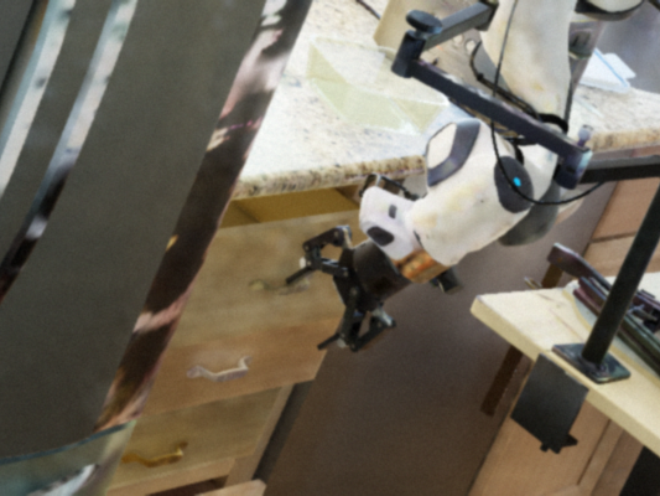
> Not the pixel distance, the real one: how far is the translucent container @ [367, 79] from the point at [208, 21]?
0.96 metres.
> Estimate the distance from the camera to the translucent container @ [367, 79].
3.88 metres.
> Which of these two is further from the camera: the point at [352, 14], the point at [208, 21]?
The point at [352, 14].
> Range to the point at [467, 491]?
4.50 metres.
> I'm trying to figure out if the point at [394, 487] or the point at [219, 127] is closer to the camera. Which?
The point at [219, 127].
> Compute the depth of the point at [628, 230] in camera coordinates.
4.40 metres.
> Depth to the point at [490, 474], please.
4.51 metres.
